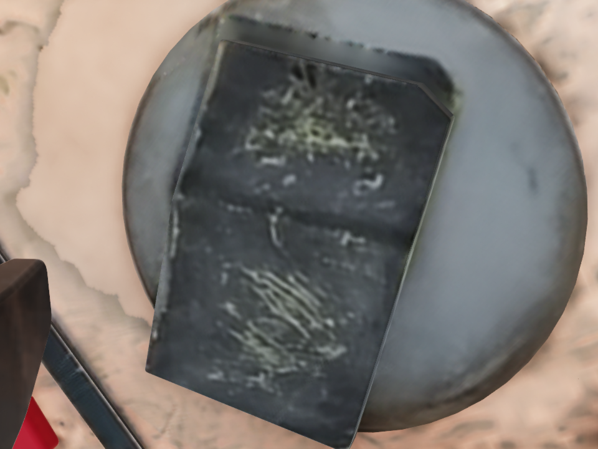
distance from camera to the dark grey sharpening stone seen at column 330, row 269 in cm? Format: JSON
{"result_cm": 22.9}

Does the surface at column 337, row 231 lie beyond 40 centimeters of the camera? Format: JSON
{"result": false}

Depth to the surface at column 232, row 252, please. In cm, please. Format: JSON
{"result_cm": 23.5}

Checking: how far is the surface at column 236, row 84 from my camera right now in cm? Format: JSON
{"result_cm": 22.1}

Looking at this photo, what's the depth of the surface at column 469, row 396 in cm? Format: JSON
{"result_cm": 24.2}

